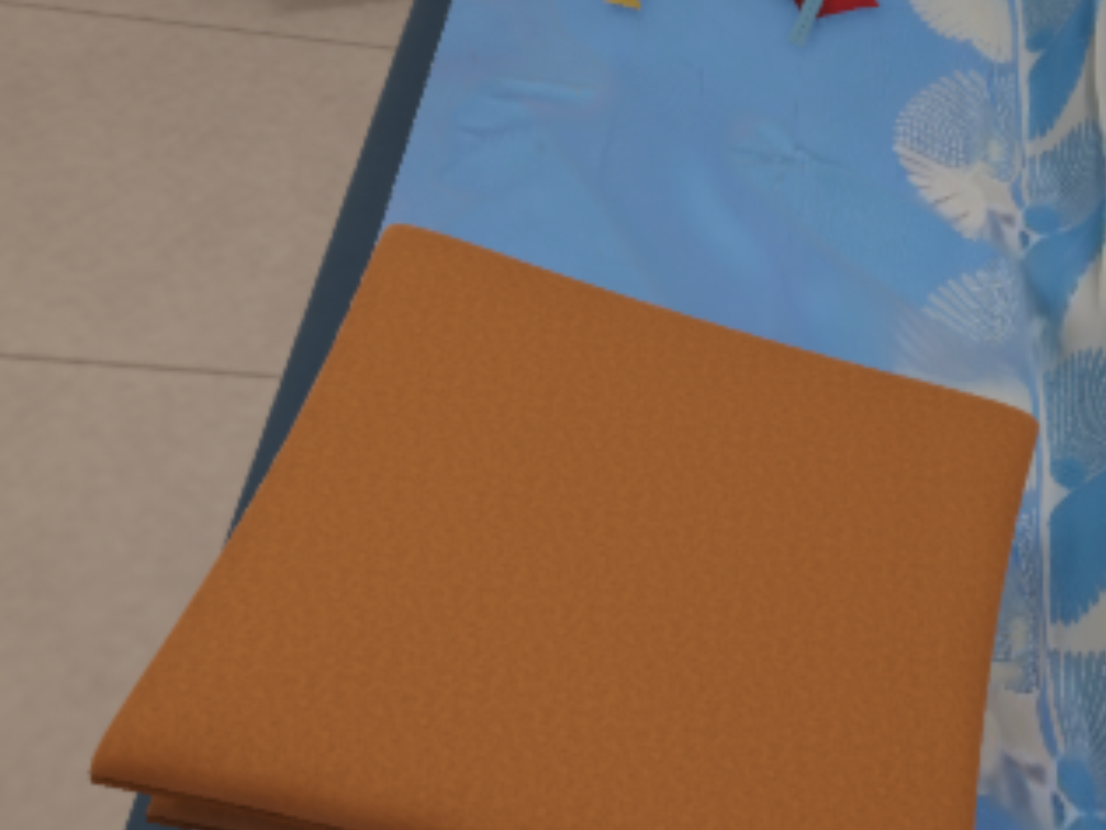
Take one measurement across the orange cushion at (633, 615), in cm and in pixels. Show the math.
Physical size ≈ 44.9 cm
Edges: (252, 503), (982, 718)
Apparent size = √((982 - 252)² + (718 - 503)²) = 761 px
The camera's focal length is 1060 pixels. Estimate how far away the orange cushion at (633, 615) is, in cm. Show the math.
Depth = focal length × physical size / apparent size = 1060 × 44.9 / 761 = 62.5 cm
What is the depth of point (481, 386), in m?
0.674
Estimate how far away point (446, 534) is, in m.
0.625
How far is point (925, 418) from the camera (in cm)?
71.7
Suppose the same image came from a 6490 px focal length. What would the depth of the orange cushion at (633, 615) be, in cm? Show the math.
Depth = focal length × physical size / apparent size = 6490 × 44.9 / 761 = 382.9 cm
